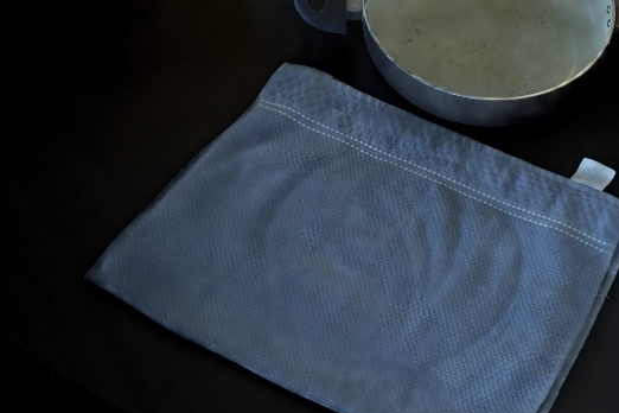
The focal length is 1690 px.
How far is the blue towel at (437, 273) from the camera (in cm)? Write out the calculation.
True size ≈ 43.5 cm
Endpoints: (191, 160), (584, 341)
Size in pixels = √((584 - 191)² + (341 - 160)²) = 433 px
Distance from the camera = focal length · true size / size in pixels = 1690 · 43.5 / 433 = 169.8 cm
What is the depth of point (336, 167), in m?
1.715
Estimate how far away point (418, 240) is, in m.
1.676
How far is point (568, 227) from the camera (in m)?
1.692
